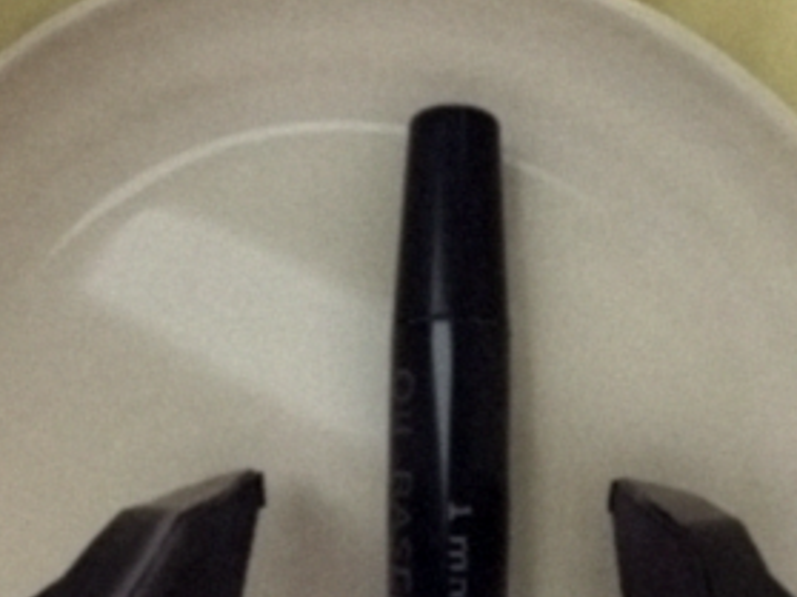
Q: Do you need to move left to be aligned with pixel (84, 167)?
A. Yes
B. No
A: A. Yes
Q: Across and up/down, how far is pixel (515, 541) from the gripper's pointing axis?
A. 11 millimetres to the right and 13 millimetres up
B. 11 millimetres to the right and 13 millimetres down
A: B. 11 millimetres to the right and 13 millimetres down
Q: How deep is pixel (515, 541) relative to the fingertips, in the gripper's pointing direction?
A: 6 millimetres.
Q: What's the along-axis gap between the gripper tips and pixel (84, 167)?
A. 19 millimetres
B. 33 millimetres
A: B. 33 millimetres
